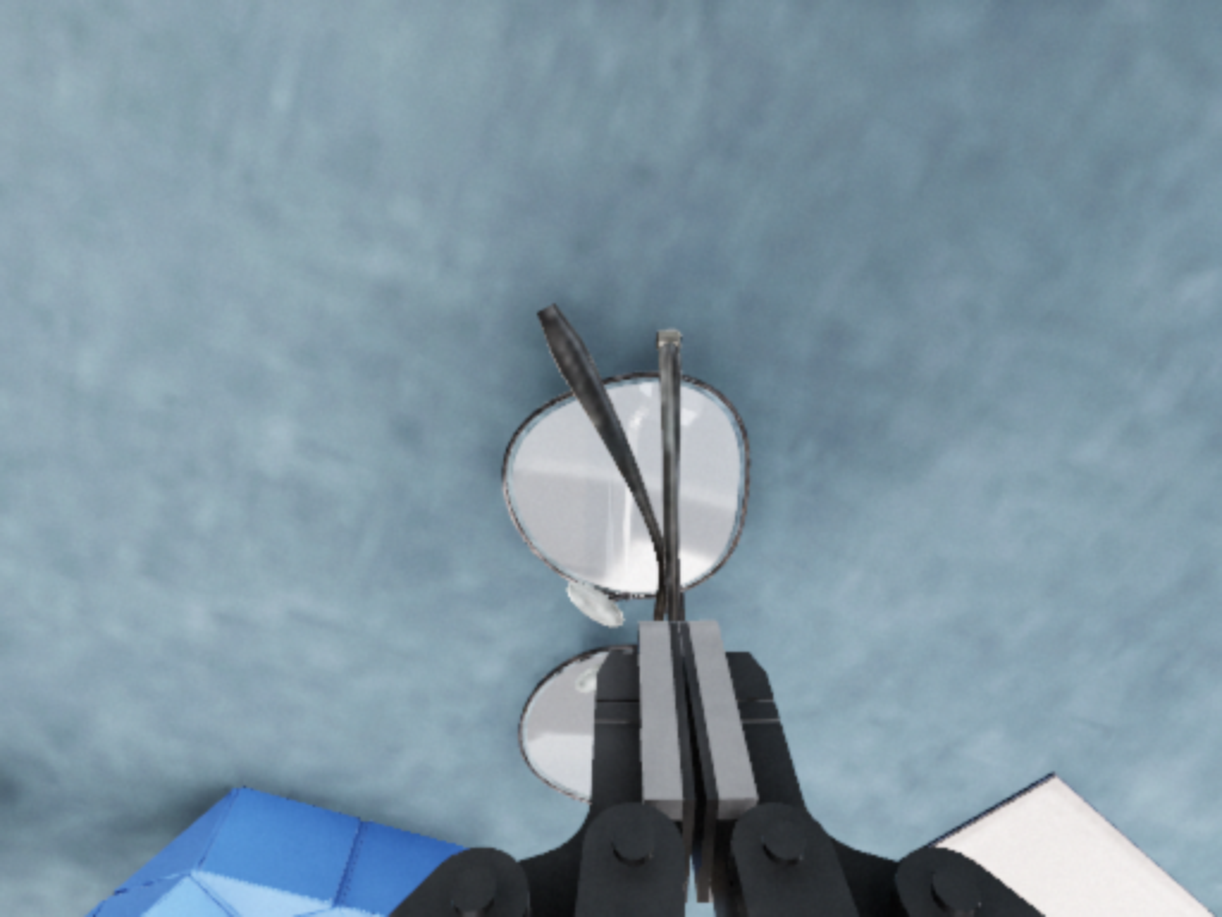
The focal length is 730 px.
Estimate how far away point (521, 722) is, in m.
0.177
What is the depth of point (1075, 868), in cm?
20.7
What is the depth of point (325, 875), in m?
0.181
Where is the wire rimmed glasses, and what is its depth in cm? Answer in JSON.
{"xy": [612, 447], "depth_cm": 13.1}
